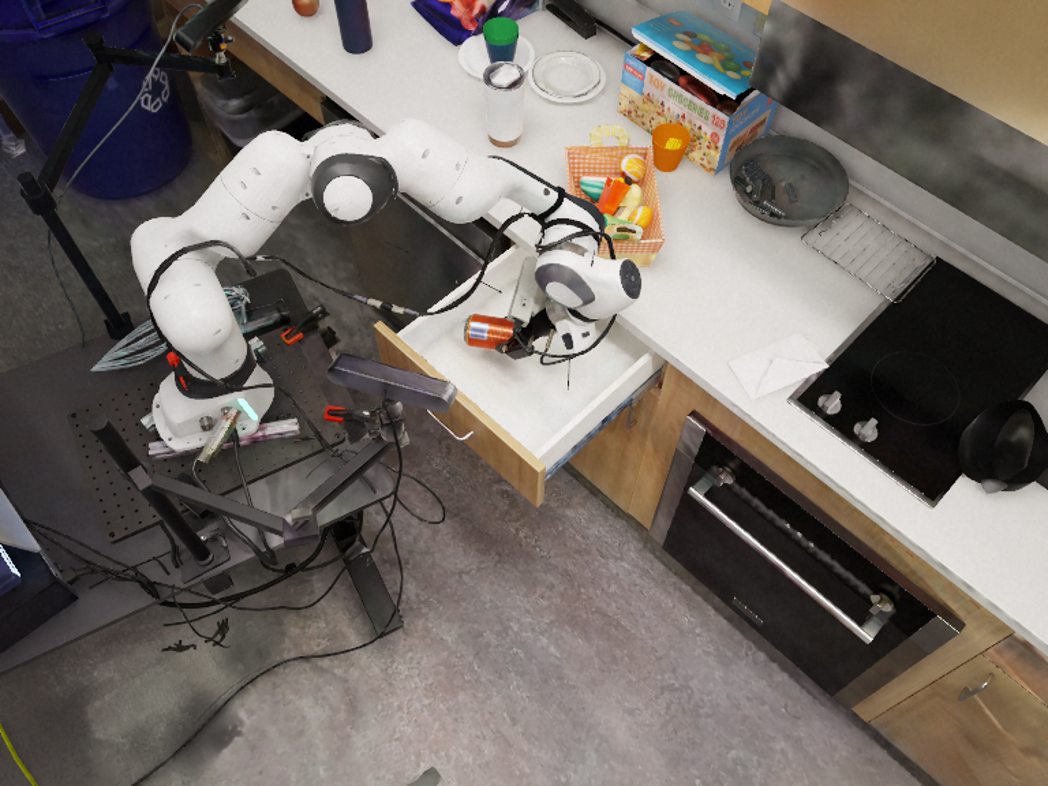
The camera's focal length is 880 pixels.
Estimate the true distance between the orange-red soda can at x=496, y=326 and the white tumbler at x=508, y=112.
a) 0.5 m
b) 0.8 m
Answer:
a) 0.5 m
the dark blue bottle vs the orange-red soda can, which is further away
a) the orange-red soda can
b) the dark blue bottle
Answer:
b) the dark blue bottle
